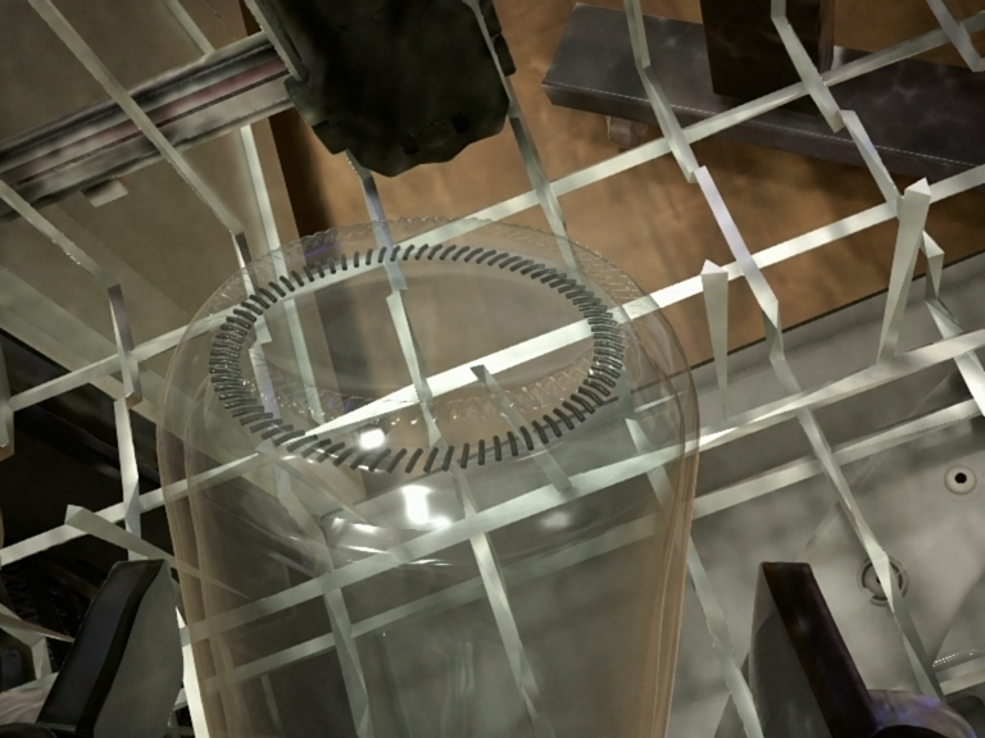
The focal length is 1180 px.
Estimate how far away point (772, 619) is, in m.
0.158
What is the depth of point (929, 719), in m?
0.142
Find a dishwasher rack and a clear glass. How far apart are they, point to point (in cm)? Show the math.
Dishwasher rack: pixel (367, 68), depth: about 30.3 cm
Clear glass: pixel (366, 543), depth: about 13.5 cm
Difference across the image: about 9.9 cm
Depth difference = 30.3 - 13.5 = 16.8 cm
Distance = sqrt(difference across the image^2 + depth difference^2) = sqrt(9.9^2 + 16.8^2) = 19.5 cm
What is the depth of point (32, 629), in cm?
27.3
